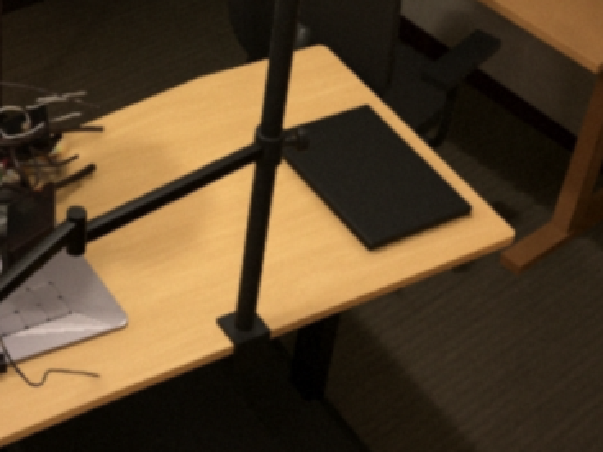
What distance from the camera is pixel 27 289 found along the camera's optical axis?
2479mm

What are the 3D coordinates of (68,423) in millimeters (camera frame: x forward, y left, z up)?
(3081, 498, -422)

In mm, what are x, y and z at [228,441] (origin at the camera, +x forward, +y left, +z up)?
(3096, 157, -465)

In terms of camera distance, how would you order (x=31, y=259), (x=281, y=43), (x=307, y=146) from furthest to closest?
(x=307, y=146)
(x=281, y=43)
(x=31, y=259)

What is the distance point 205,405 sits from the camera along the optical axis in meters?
3.16

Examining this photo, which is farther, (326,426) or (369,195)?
(326,426)

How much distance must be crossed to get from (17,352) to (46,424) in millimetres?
144

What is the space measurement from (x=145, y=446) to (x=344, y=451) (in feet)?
1.52

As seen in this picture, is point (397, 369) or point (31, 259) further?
point (397, 369)

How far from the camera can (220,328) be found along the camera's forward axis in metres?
2.48

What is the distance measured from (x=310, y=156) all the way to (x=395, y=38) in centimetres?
47.3

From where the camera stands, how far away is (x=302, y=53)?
3119mm

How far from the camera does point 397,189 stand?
278.2 cm

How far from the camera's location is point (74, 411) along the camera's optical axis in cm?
231.7

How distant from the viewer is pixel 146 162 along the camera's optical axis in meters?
2.78

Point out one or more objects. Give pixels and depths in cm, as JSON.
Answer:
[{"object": "laptop", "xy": [374, 184], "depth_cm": 278.4}]

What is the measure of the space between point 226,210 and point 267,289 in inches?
8.55

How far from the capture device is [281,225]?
269.5 cm
